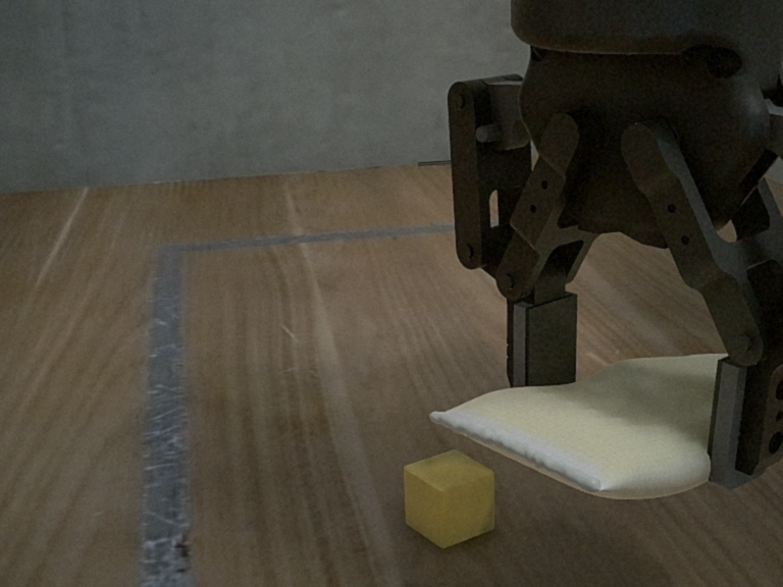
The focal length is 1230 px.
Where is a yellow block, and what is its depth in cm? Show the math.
Pixel: (431, 504)
Edges: (447, 451), (451, 546)
Apparent span = √((451 - 447)² + (546 - 451)²) = 95 px
Physical span ≈ 3.8 cm
Distance = focal length · physical span / apparent span = 1230 · 3.8 / 95 = 49.2 cm
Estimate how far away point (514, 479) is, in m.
0.507
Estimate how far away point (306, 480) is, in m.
0.513
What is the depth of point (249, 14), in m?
1.053
